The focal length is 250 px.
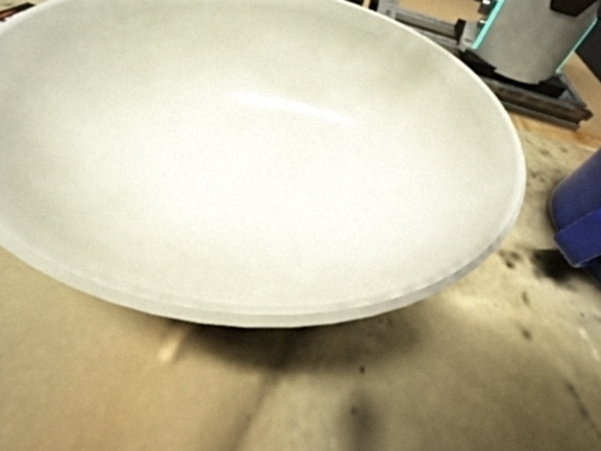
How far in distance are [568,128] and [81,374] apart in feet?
2.137

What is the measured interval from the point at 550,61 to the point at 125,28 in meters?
0.553

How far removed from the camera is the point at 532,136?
0.529 feet

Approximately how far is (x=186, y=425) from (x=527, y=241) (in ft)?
0.502

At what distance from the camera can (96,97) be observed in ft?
0.293

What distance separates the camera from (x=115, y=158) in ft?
0.286

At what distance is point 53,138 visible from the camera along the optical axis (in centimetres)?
7.3

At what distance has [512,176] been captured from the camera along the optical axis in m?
0.059

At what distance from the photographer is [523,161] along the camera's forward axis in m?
0.062

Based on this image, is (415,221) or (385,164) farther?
(385,164)

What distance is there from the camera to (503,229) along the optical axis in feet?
0.158

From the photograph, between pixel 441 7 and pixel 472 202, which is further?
pixel 441 7

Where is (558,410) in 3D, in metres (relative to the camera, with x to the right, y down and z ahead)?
(0.086, 0.062, 0.074)

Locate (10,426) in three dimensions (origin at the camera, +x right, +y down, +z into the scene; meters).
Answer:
(-0.068, 0.048, 0.069)

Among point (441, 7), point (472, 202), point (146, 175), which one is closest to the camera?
point (472, 202)

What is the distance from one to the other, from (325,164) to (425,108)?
0.164 ft

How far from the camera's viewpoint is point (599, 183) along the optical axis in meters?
0.096

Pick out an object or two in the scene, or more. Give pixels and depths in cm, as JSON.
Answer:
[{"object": "white bowl", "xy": [81, 129], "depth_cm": 8.2}]
